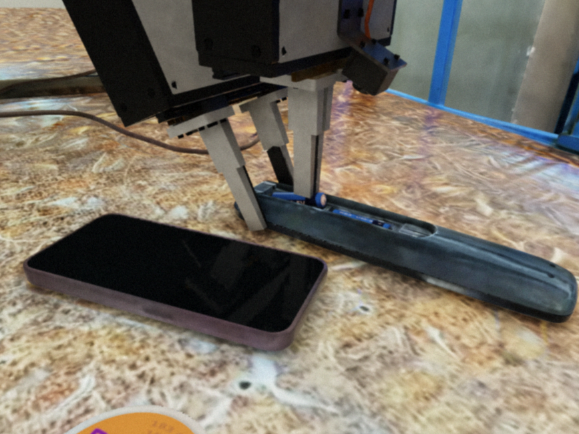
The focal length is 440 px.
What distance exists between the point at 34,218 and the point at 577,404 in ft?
1.164

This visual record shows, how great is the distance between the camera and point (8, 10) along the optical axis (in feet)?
5.577

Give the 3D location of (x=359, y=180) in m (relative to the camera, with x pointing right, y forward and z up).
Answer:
(0.066, 0.407, 0.033)

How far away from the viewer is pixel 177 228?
0.299 meters

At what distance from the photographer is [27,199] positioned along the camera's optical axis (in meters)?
0.352

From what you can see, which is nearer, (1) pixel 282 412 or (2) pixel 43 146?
(1) pixel 282 412

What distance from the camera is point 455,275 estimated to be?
0.826 ft

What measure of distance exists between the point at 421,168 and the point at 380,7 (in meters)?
0.192

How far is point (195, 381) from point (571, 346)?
19.6cm

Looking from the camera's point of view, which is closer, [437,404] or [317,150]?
[437,404]

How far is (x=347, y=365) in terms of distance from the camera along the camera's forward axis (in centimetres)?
20.8

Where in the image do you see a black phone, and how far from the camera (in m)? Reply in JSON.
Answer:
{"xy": [254, 314], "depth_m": 0.221}

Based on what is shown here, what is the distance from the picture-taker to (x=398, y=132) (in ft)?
1.784

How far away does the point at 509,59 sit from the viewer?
3.547ft

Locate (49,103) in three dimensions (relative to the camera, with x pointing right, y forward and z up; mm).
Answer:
(-298, 586, 139)

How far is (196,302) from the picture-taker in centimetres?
22.9

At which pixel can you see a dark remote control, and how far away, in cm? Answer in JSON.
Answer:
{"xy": [479, 265], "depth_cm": 24.8}

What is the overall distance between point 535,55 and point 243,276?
1.092 m
